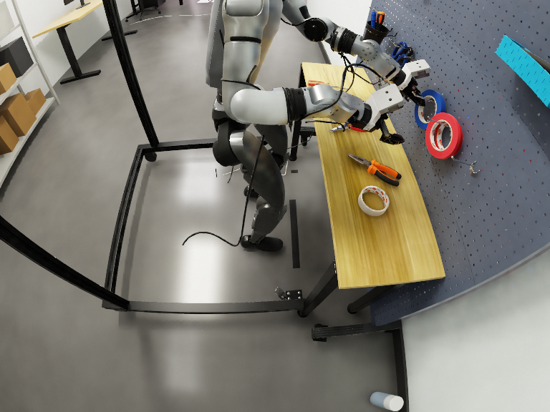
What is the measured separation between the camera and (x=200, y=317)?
1.084m

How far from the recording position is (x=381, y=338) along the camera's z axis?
3.458 ft

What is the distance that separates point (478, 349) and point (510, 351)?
134mm

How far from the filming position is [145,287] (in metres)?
1.133

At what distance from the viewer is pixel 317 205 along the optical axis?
142.7 centimetres

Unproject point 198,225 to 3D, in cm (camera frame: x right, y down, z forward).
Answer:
(-39.7, 10.2, 132.9)

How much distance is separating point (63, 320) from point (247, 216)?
116.7cm

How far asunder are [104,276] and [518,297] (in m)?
1.640

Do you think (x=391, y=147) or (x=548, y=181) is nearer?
(x=548, y=181)

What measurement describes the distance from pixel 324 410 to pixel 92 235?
4.834 feet

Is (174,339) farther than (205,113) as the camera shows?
No

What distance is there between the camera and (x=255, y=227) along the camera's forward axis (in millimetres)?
1056

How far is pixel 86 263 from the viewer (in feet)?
3.820

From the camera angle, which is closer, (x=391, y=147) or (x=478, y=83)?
(x=478, y=83)

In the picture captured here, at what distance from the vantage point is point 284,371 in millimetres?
975

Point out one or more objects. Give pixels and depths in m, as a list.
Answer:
- red tape roll (442, 152): 0.544 m
- bright blue bin (535, 77): 0.225 m
- white tape roll (374, 189): 0.672 m
- light blue cylinder (382, 401): 0.793 m
- dark cup holder (372, 37): 0.757 m

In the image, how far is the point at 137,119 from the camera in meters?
1.774

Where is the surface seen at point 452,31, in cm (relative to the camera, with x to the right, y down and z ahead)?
(44.7, -44.2, 46.2)
